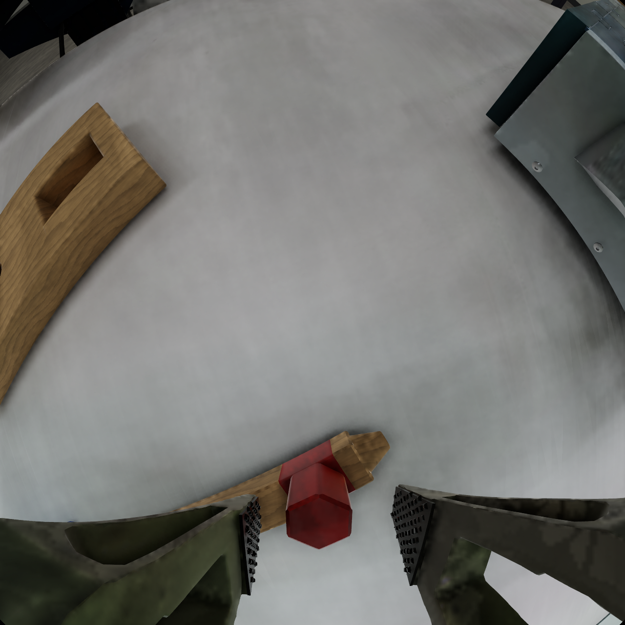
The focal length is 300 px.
The side offset from the fingertips to the block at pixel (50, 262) works out to 4 inches left.
The vertical component of the block's offset from the gripper axis, in the wrist image, is 3 inches up.
Measured left/right from the fingertips, point (491, 249) sits 3 inches right.
The Euclidean distance from the gripper fingertips to point (539, 468) is 5 inches.
The lateral offset of point (213, 490) from the gripper fingertips is 2 inches left.
